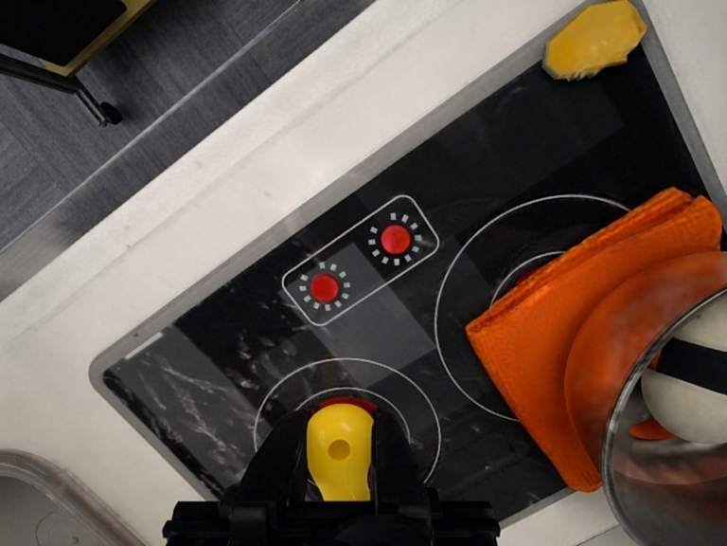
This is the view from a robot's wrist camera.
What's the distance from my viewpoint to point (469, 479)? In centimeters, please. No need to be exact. Depth: 18 centimeters.
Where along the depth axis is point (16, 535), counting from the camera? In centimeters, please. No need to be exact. That's 28 centimeters.
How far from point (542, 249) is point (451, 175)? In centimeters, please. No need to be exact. roughly 5 centimeters
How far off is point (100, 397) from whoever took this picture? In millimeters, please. Its depth is about 176 millimeters.
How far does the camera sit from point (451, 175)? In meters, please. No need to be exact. Roughly 0.15 meters.
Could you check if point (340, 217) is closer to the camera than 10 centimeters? no
